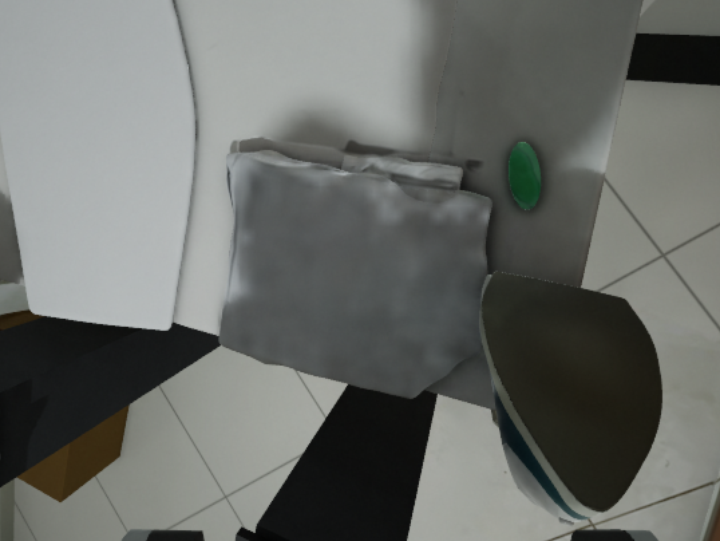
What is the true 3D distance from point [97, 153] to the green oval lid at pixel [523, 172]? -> 19.4 inches.
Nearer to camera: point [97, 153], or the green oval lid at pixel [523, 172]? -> The green oval lid at pixel [523, 172].
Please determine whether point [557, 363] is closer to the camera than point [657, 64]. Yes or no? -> Yes.
